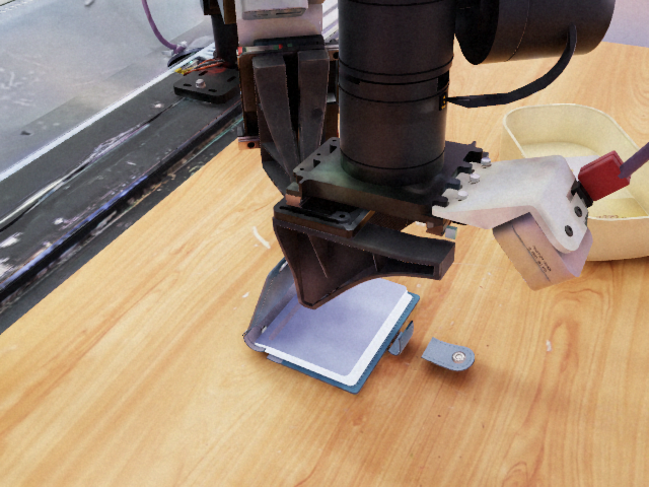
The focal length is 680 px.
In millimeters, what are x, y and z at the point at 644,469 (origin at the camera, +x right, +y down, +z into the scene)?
(181, 128, 384)

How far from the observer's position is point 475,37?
1.075ft

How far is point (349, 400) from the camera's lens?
429 millimetres

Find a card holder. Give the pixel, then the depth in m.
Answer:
(320, 339), 0.457 m

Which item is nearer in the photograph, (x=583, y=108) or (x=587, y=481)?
(x=587, y=481)

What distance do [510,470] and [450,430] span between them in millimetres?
41

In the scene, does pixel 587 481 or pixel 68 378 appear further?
pixel 68 378

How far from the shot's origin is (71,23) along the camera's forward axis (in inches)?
38.64

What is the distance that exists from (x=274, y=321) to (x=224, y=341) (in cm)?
3.7

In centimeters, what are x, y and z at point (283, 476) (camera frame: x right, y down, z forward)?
(-2.3, 13.3, 38.7)

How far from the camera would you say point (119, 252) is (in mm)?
557

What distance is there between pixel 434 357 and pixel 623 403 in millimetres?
118

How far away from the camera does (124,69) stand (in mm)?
845

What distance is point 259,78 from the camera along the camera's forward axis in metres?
0.460

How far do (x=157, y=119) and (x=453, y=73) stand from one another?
1.159 feet

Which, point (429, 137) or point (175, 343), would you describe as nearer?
point (429, 137)

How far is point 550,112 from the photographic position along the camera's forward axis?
0.649 meters

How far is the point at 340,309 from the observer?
47.9 cm
